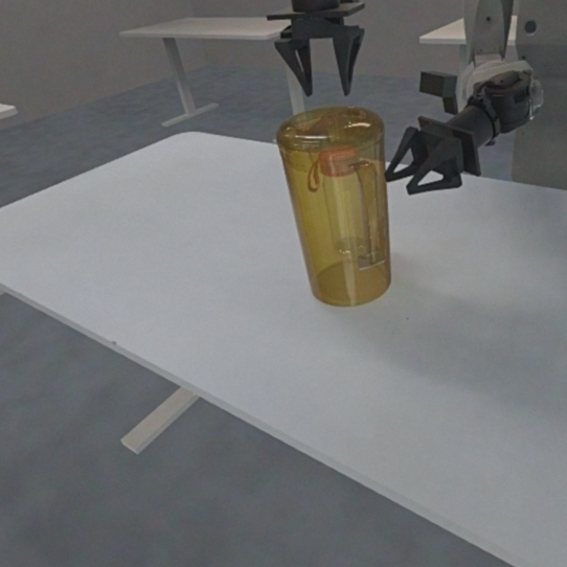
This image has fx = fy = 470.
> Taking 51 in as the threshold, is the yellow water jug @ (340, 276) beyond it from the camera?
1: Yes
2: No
2
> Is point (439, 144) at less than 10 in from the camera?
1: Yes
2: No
2
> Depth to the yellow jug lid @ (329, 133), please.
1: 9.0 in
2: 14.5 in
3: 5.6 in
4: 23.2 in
4
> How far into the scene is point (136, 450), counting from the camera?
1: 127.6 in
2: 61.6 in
2
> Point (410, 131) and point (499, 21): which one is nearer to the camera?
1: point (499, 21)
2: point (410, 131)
2
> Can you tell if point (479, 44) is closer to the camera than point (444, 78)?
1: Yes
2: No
2
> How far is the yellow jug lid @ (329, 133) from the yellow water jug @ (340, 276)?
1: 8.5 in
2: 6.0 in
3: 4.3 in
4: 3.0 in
1
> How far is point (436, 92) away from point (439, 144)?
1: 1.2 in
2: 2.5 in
2
